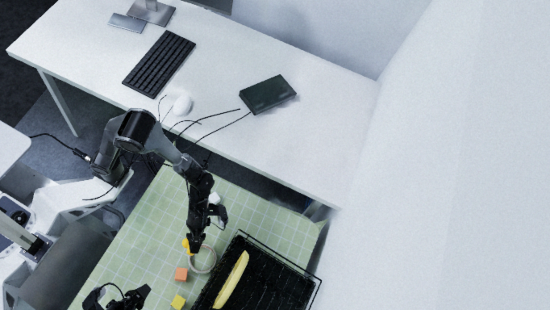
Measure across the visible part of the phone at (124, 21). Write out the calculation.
Physical span: about 14.9 cm
Endpoints: (110, 18), (144, 27)
Apparent span = sqrt((144 - 110)^2 + (27 - 18)^2) = 35 px
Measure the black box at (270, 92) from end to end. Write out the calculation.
Physical span: about 19.8 cm
Endpoints: (245, 104), (289, 84)
Apparent span = sqrt((289 - 245)^2 + (104 - 84)^2) = 48 px
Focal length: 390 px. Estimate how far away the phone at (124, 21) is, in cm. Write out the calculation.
Distance from the camera = focal length * physical span / apparent span = 390 * 14.9 / 35 = 166.0 cm
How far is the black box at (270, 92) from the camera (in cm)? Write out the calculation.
Distance from the camera = focal length * physical span / apparent span = 390 * 19.8 / 48 = 160.9 cm
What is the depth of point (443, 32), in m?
1.084
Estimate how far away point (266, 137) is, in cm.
145.6
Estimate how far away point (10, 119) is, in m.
2.176
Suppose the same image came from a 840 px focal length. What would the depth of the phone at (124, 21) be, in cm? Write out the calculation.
Distance from the camera = focal length * physical span / apparent span = 840 * 14.9 / 35 = 357.6 cm
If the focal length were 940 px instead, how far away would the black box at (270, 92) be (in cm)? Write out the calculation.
Distance from the camera = focal length * physical span / apparent span = 940 * 19.8 / 48 = 387.8 cm
